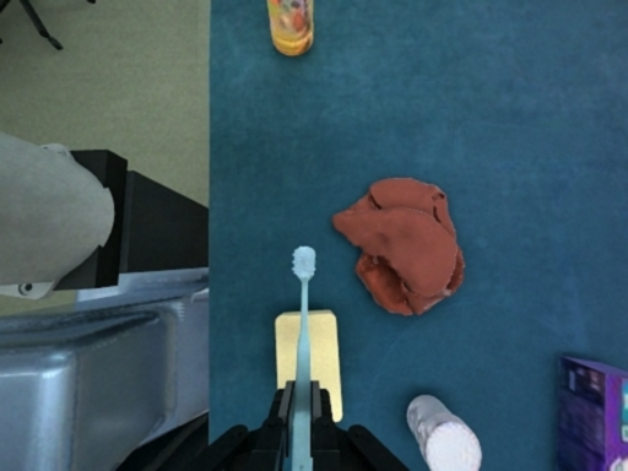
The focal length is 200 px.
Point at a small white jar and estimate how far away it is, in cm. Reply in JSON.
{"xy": [423, 404], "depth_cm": 22.4}
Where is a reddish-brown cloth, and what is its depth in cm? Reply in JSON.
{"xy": [409, 228], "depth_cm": 23.6}
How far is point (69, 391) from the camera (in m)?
0.23
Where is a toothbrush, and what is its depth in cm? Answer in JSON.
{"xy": [302, 409], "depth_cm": 14.4}
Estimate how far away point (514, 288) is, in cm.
25.7
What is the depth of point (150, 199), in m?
0.29
